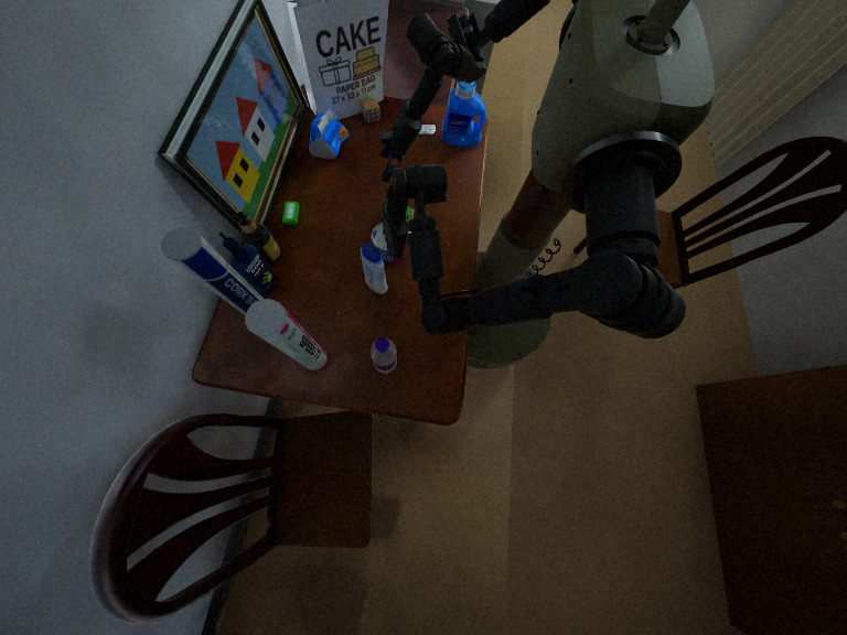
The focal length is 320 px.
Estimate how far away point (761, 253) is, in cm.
124.5
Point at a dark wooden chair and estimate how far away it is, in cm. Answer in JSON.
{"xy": [335, 512], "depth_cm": 113.4}
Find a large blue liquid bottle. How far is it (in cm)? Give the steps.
Location: (461, 98)
Edges: (446, 108), (485, 118)
Apparent size = √((485 − 446)² + (118 − 108)²) = 40 px
Actual size ≈ 14.3 cm
Depth = focal length × actual size / apparent size = 320 × 14.3 / 40 = 114.4 cm
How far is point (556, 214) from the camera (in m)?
0.796
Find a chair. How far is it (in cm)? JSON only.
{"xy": [800, 155], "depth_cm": 120.2}
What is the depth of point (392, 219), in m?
0.741
